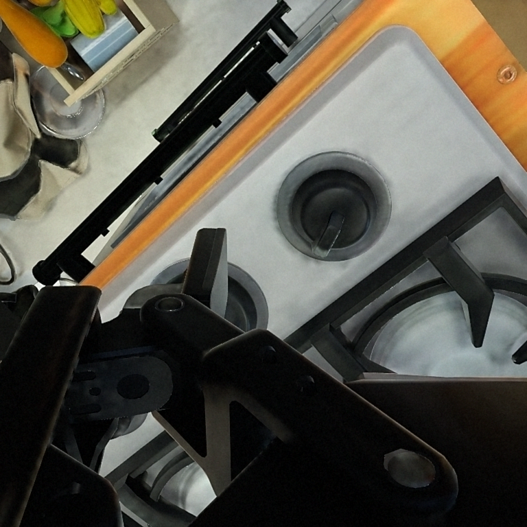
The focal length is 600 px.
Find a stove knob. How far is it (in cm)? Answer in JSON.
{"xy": [328, 194], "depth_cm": 24.4}
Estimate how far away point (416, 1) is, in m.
0.24
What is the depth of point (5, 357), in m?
0.10
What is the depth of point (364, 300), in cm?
26.6
